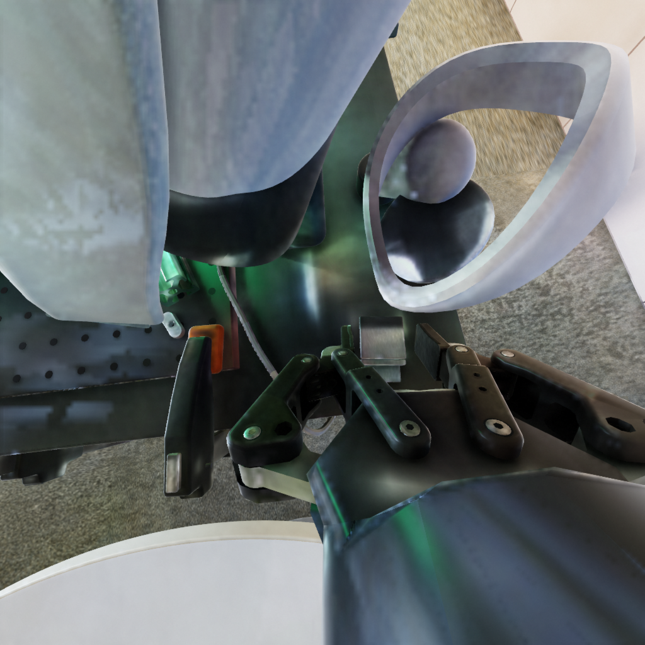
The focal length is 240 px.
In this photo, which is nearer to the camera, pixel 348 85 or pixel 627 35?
pixel 348 85

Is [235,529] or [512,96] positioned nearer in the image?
[512,96]

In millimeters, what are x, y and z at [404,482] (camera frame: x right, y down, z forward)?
(21, 41, 61)

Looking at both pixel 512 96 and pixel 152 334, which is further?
pixel 152 334

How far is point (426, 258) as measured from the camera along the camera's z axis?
0.13 metres

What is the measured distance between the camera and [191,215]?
6.4cm

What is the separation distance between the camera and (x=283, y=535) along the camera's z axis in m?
0.25

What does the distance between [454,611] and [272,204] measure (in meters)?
0.08

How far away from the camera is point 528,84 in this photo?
82 millimetres

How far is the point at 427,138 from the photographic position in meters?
0.10

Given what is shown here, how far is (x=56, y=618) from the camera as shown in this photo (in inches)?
9.61

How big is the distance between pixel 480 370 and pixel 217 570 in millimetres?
328

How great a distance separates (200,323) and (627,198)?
1667mm

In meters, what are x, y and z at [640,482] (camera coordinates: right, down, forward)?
(0.089, 0.045, 0.067)

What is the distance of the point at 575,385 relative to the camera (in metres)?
0.09

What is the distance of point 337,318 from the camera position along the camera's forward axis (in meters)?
0.19

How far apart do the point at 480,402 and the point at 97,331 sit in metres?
0.25
